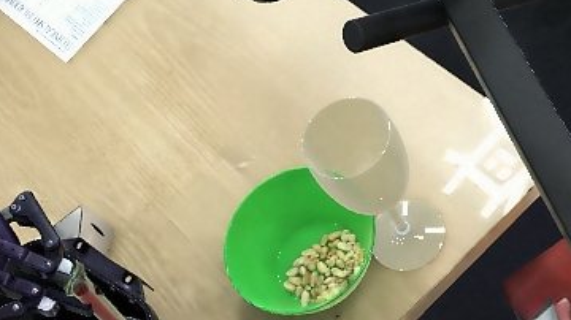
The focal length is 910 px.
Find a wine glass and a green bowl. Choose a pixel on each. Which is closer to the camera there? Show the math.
Wine glass: at (379, 176), depth ≈ 74.4 cm
Green bowl: at (257, 235), depth ≈ 94.9 cm
Compare the depths: 74.4 < 94.9
Closer: wine glass
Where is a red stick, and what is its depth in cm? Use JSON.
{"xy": [76, 273], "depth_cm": 69.2}
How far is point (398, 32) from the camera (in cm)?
43.8
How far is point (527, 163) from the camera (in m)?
0.40
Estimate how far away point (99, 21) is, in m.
1.21
